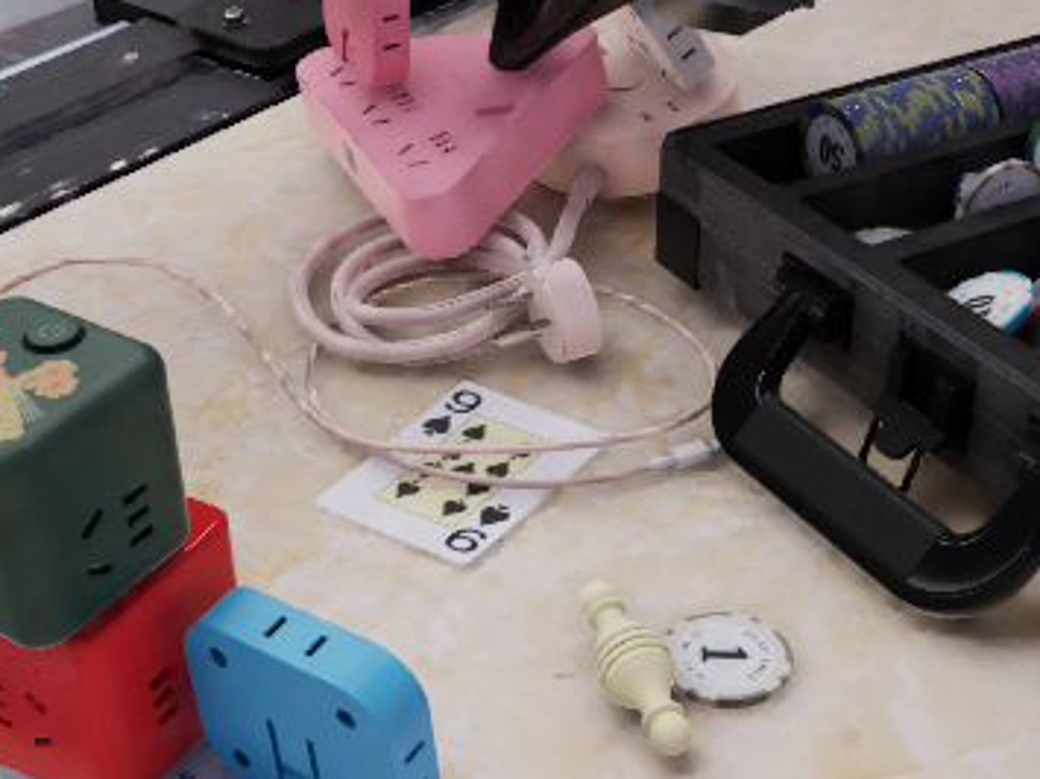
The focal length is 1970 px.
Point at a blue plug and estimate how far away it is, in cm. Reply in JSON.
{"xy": [367, 768], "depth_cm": 46.8}
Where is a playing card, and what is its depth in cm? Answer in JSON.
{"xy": [461, 522], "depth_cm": 64.5}
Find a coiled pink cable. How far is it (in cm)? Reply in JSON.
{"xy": [549, 300], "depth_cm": 70.9}
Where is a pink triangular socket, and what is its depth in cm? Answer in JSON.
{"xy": [429, 144], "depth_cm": 78.8}
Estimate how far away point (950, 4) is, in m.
1.007
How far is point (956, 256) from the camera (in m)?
0.678
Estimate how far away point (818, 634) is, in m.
0.592
